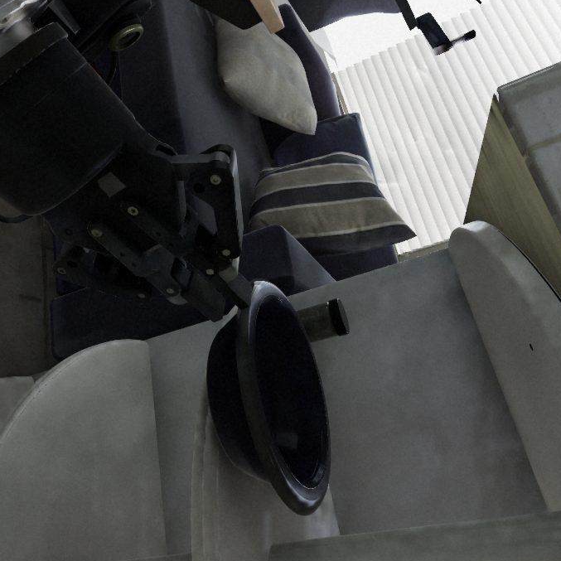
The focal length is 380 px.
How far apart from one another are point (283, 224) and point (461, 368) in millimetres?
628

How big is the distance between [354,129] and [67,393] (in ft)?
4.380

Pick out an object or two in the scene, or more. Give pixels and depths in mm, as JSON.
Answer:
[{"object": "dark bowl", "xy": [280, 423], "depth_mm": 396}, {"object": "light grey pillow", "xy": [268, 68], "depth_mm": 1191}]

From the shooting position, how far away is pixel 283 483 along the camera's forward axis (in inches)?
10.19

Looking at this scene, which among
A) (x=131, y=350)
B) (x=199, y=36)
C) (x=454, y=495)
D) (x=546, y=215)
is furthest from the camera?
(x=199, y=36)

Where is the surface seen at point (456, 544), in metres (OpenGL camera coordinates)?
(0.123, -0.185, -0.273)

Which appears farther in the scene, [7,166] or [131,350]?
[131,350]

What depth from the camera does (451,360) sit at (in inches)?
19.53

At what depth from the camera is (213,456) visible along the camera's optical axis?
11.43 inches

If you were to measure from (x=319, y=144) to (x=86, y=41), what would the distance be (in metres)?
1.333

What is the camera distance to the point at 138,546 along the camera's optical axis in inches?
20.76

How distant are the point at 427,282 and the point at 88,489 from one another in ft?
1.682

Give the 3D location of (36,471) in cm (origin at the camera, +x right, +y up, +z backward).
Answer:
(-27.1, -21.2, -42.9)

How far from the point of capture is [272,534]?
1.092 feet

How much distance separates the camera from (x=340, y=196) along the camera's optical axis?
105.4 cm

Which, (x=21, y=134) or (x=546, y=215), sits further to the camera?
(x=546, y=215)

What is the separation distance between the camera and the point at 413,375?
50.8 cm

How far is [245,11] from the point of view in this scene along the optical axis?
0.621 m
